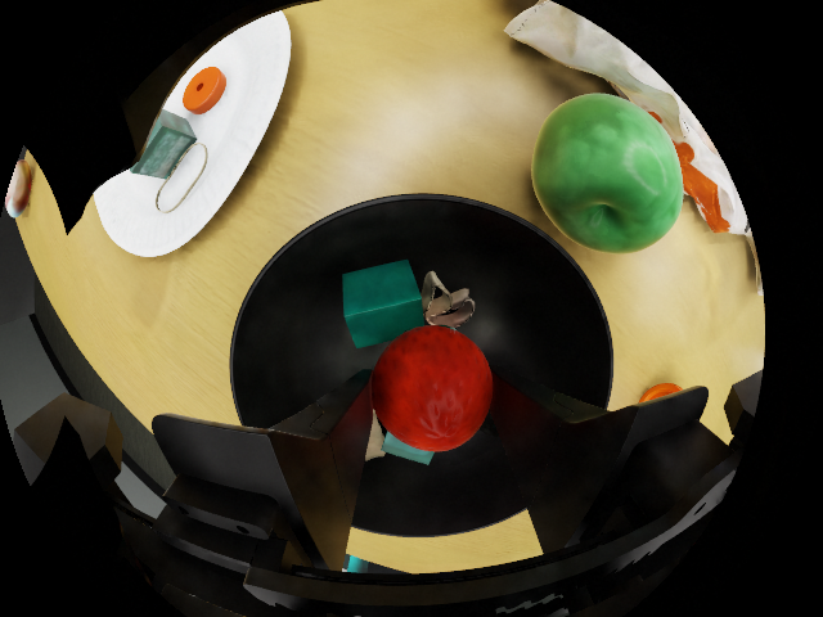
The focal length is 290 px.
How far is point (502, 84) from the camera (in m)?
0.134
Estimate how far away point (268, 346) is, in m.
0.131
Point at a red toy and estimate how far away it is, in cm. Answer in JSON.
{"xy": [448, 368], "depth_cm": 8.8}
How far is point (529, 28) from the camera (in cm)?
9.2
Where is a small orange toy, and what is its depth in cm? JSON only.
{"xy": [198, 100], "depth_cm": 12.4}
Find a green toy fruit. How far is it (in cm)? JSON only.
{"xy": [584, 153], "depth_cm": 8.5}
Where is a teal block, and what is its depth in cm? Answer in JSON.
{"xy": [368, 293], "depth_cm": 12.7}
